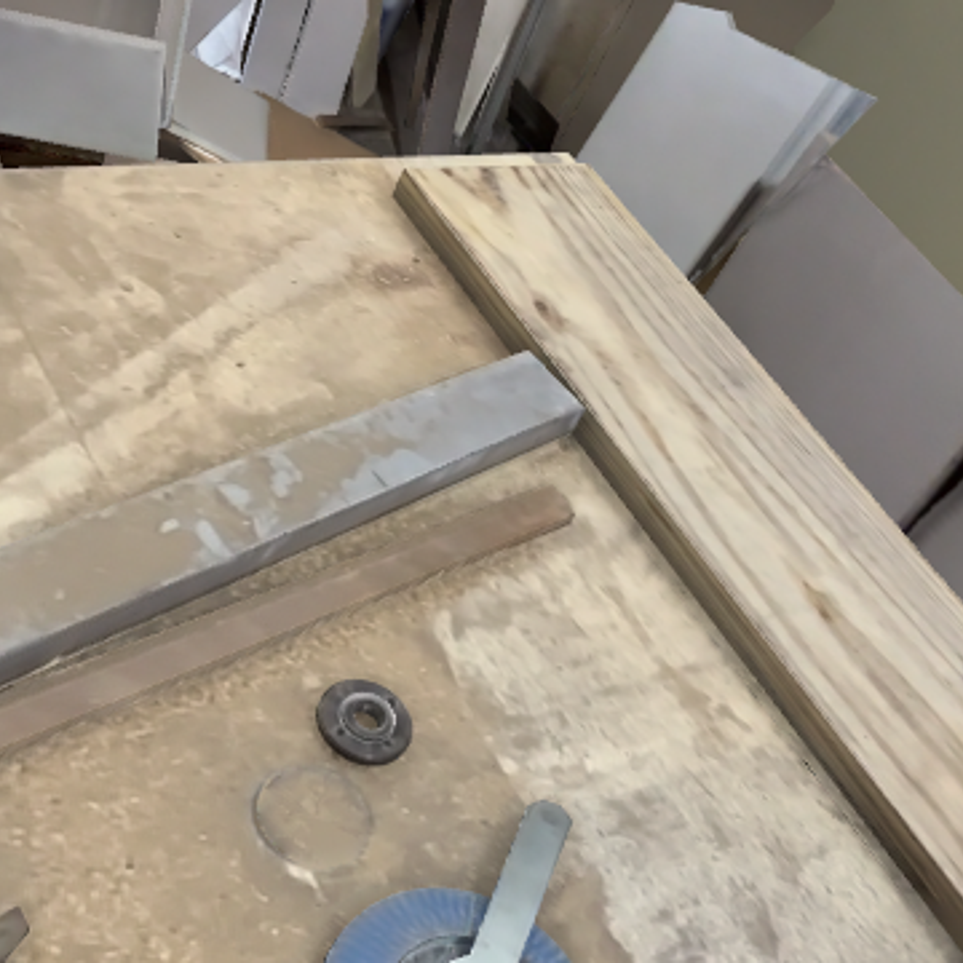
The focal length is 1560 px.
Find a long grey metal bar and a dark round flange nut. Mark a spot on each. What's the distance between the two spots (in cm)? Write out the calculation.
Long grey metal bar: pixel (175, 549), depth ≈ 63.5 cm
Dark round flange nut: pixel (333, 707), depth ≈ 63.3 cm
Gap in the image plane ≈ 9.1 cm
Depth gap = 63.5 - 63.3 = 0.2 cm
Total distance = √(gap in the image plane² + depth gap²) = √(9.1² + 0.2²) = 9.1 cm
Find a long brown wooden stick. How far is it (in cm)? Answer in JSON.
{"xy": [172, 662], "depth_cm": 61.2}
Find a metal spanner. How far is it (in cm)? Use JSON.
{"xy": [509, 900], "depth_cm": 58.8}
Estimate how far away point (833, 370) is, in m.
2.196
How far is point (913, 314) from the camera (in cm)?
215.1
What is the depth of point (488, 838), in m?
0.625
